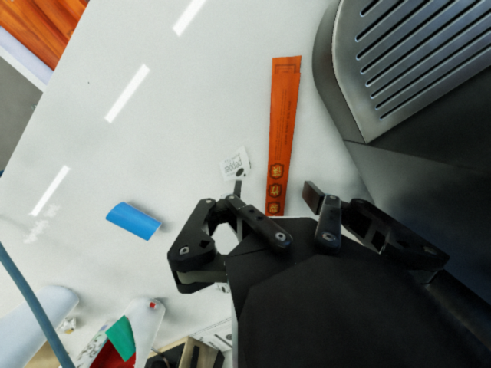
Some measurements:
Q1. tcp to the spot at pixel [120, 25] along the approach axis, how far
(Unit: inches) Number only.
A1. 1.0

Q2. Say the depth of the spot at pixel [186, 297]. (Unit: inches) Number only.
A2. 12.1

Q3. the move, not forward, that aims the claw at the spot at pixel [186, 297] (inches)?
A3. left 6.2 / down 10.8

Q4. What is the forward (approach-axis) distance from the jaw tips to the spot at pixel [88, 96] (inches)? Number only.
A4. 1.1

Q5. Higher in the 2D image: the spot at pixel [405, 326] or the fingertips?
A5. the fingertips

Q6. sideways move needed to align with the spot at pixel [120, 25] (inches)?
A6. left 5.8

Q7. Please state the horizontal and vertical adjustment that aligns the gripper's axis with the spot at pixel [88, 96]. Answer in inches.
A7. left 8.0 / up 3.8

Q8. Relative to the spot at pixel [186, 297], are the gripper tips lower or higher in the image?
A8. higher

